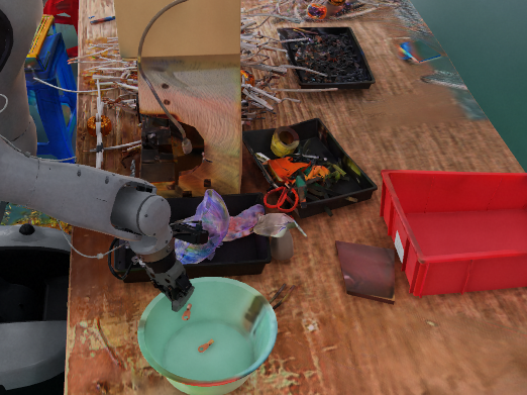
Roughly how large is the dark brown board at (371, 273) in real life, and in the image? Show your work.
True size: about 12.3 cm
Edges: (341, 268), (394, 277)
Size in the image = sqrt((394 - 341)^2 + (277 - 268)^2) = 54 px
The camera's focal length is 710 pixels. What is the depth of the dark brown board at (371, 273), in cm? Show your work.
Depth = focal length * true size / size in the image = 710 * 12.3 / 54 = 161.7 cm
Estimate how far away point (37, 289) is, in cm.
230.1
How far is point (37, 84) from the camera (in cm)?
268.1
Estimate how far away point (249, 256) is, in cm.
170.4
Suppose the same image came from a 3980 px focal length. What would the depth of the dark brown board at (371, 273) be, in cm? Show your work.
Depth = focal length * true size / size in the image = 3980 * 12.3 / 54 = 906.6 cm
